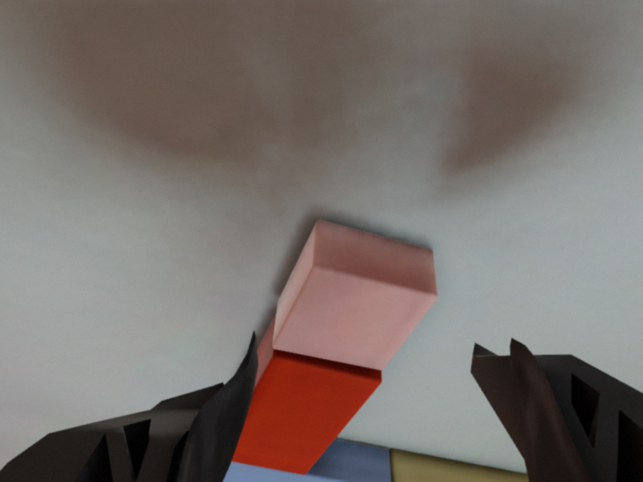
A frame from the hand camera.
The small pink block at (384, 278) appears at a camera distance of 5 in.
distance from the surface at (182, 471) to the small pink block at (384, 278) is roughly 3 in
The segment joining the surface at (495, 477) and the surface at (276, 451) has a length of 3 in.
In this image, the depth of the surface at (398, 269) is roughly 5 in.
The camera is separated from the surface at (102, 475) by 3 in.
